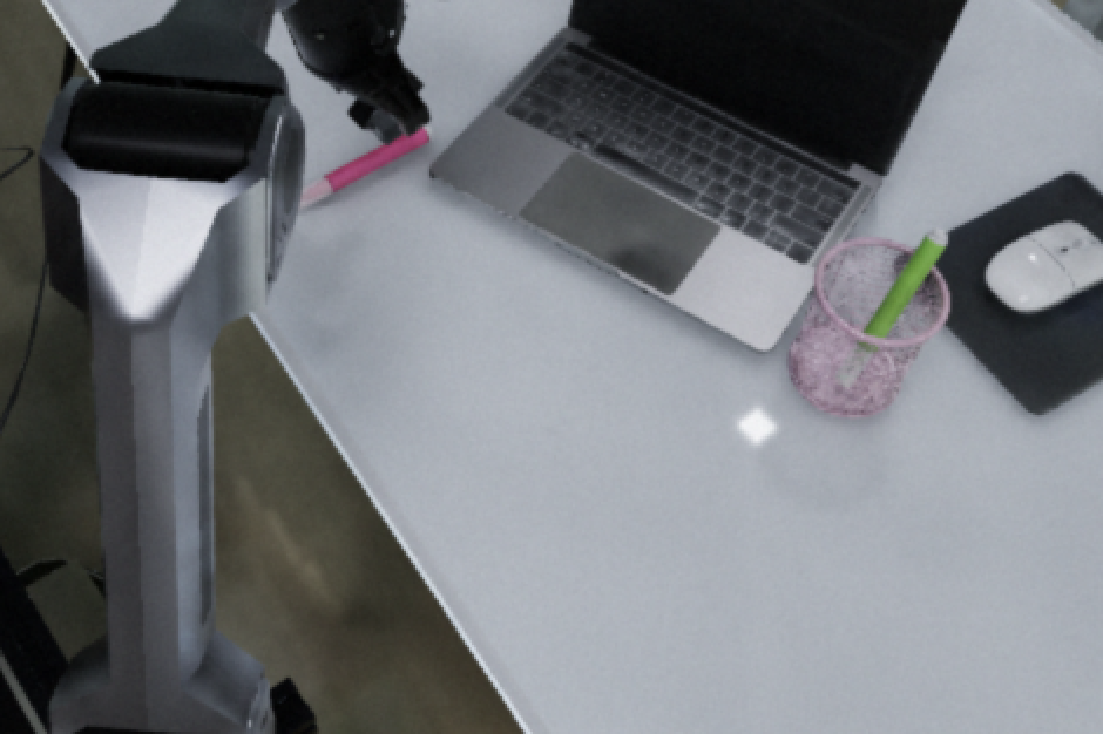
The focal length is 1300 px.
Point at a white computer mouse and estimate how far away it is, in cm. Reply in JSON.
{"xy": [1026, 289], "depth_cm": 93.9}
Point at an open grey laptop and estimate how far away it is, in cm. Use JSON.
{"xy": [719, 148], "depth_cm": 102.0}
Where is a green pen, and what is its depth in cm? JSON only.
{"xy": [881, 329], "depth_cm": 86.9}
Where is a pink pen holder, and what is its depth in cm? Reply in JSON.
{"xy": [813, 369], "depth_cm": 91.3}
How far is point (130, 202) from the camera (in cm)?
50.6
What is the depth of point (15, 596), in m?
0.827
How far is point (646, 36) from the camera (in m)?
1.058
